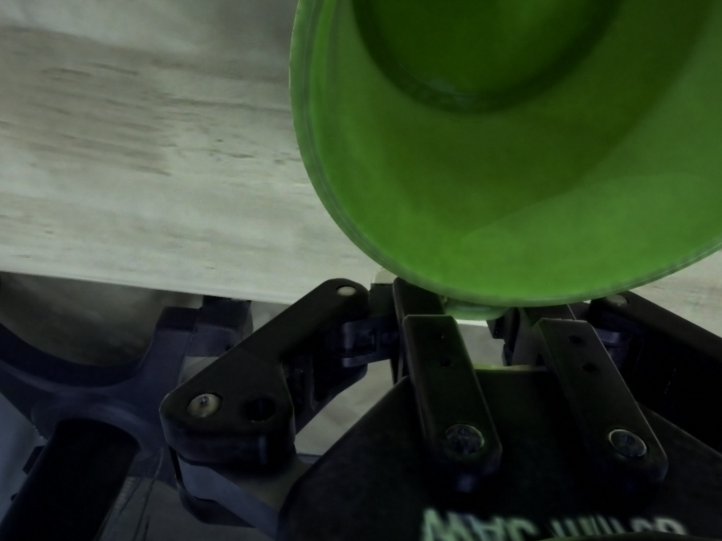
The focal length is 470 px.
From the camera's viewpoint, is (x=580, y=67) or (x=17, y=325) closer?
(x=580, y=67)

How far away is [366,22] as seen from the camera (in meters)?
0.141

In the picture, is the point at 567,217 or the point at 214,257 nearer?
the point at 567,217

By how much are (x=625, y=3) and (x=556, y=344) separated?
10.1 cm

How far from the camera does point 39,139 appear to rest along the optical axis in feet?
0.600

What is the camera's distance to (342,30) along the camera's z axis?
106mm

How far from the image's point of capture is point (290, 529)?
0.071 meters

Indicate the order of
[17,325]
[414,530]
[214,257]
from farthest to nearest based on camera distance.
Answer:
1. [17,325]
2. [214,257]
3. [414,530]

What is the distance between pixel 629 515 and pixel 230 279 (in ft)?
0.639

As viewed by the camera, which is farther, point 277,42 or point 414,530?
point 277,42

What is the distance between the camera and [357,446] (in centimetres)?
8.1

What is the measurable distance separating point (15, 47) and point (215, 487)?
0.533 feet

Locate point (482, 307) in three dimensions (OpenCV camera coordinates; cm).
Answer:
(3.1, 0.9, 12.0)

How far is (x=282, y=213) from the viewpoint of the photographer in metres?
0.203

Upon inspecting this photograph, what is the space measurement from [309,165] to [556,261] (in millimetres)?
58

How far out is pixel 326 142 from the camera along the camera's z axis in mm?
78

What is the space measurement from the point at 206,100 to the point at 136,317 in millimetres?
1315

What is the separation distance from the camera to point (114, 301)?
1294 millimetres

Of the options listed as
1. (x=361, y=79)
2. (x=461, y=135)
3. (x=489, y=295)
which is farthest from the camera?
(x=461, y=135)

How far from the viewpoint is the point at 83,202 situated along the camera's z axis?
20.3cm

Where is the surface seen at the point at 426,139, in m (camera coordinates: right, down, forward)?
(0.019, -0.038, 0.136)

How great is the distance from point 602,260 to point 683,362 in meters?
0.033

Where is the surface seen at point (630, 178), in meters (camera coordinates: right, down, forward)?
(0.061, -0.021, 0.105)
